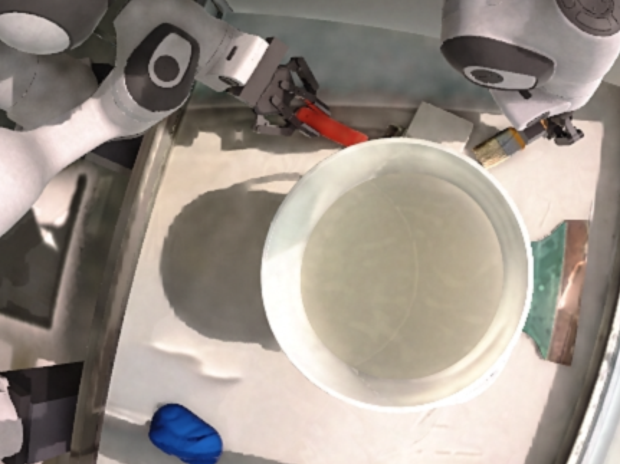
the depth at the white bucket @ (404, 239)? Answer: 18.7 inches
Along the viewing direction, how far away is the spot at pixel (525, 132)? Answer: 17.9 inches
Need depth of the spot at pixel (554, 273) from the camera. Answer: 22.7 inches
